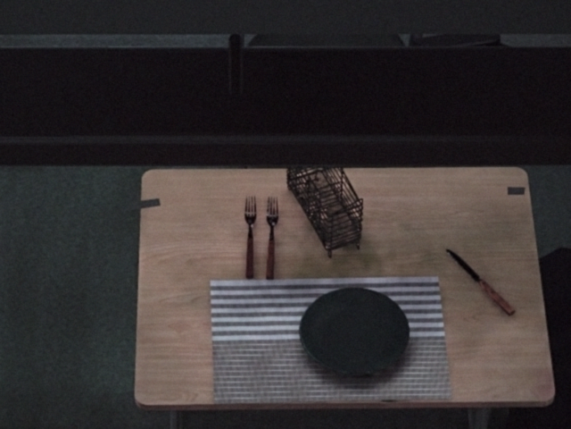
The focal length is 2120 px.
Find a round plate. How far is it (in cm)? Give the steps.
Position in the image: (364, 315)
Edge pixels: (299, 331), (409, 331)
Apparent span = 409 - 299 = 110 px
Actual span: about 21.2 cm
Depth = focal length * actual span / apparent span = 2120 * 21.2 / 110 = 408.6 cm
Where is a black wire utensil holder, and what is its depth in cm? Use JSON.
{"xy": [323, 242], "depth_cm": 421.1}
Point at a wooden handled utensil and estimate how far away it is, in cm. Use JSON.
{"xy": [270, 250], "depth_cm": 422.4}
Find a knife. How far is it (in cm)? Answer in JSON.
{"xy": [508, 309], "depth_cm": 413.2}
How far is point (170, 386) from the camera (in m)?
4.014
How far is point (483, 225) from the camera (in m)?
4.288
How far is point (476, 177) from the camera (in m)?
4.375
